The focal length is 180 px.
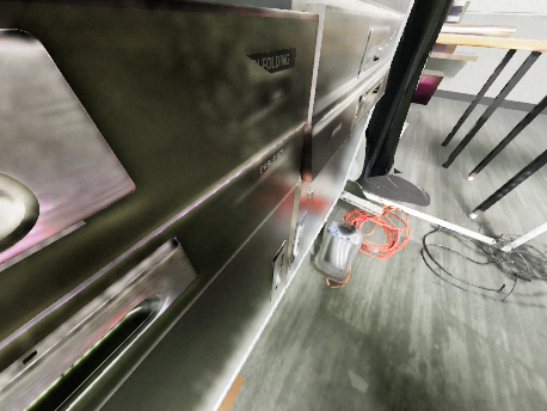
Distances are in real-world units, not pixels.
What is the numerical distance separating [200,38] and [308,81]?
0.13m

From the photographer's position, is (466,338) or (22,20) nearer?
(22,20)

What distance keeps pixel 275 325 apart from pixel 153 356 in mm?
605

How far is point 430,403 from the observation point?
0.50 meters

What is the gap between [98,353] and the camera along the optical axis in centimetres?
10.3

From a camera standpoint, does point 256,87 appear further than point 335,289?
No

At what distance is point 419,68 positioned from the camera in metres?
0.74

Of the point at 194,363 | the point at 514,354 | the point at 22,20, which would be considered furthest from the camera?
the point at 514,354

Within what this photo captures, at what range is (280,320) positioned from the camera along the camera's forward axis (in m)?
0.66

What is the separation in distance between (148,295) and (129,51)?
0.378 ft

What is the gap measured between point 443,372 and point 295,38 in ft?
3.10

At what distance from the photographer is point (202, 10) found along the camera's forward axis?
0.266ft

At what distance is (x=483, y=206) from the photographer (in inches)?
37.55

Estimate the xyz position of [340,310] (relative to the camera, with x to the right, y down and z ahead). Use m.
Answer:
(0.264, 0.407, 0.680)

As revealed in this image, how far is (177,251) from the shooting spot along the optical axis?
11.2 centimetres

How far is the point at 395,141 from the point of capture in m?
0.87

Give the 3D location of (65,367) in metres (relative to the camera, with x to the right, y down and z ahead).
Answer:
(-0.092, 0.072, 0.081)

